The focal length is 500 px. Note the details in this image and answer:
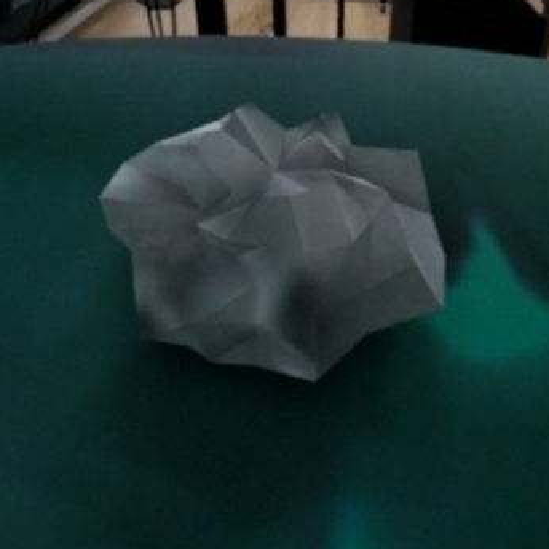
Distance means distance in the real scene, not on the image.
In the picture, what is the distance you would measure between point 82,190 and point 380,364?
12.6cm

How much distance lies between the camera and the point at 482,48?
0.850 meters

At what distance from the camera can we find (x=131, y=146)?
0.201m

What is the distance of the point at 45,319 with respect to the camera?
0.140 m

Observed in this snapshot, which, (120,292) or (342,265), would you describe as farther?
(120,292)

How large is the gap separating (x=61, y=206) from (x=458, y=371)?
146mm

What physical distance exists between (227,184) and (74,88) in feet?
0.586

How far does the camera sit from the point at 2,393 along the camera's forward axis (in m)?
0.122

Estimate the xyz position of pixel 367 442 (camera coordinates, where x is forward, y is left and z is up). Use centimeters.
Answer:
(11.5, -2.3, -4.0)

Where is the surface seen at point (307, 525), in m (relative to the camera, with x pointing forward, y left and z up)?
(0.102, -0.008, -0.056)

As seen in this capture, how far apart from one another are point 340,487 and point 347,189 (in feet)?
0.225

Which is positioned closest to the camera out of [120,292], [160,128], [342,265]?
[342,265]

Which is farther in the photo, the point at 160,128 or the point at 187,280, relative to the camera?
the point at 160,128

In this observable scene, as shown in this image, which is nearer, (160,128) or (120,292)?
(120,292)

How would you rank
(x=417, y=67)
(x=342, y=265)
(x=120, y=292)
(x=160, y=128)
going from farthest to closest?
(x=417, y=67) > (x=160, y=128) > (x=120, y=292) > (x=342, y=265)

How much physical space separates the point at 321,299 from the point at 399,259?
2.1cm

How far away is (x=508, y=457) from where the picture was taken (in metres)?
0.110

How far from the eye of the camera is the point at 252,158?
119 mm

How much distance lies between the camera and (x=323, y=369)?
0.109 metres

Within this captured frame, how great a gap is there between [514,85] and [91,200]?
0.219 metres

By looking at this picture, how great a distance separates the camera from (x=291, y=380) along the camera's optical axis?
12.8 centimetres

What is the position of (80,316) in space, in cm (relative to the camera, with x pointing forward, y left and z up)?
(14.1, 5.7, -1.3)

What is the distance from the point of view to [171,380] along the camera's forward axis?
5.02 inches
